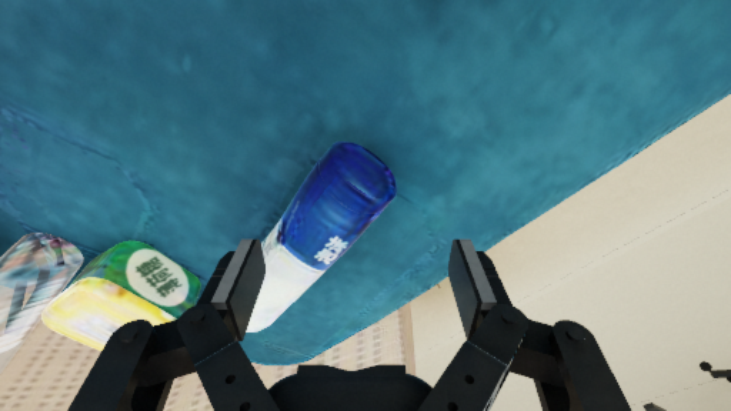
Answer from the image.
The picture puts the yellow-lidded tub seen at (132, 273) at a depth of 250 millimetres.
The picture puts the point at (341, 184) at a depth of 182 millimetres.
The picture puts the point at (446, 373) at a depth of 88 millimetres.
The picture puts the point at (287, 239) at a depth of 211 millimetres.
